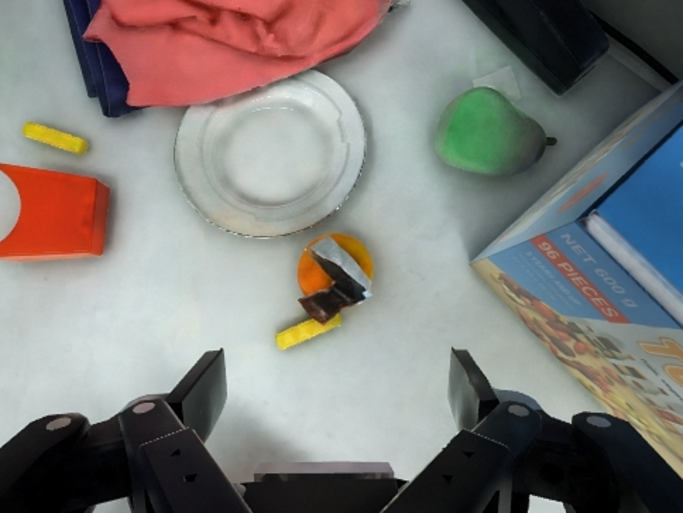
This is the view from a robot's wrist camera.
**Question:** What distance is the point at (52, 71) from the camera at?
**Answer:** About 14.2 in.

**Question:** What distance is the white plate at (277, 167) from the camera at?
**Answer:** About 13.2 in.

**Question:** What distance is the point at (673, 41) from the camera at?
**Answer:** About 12.1 in.

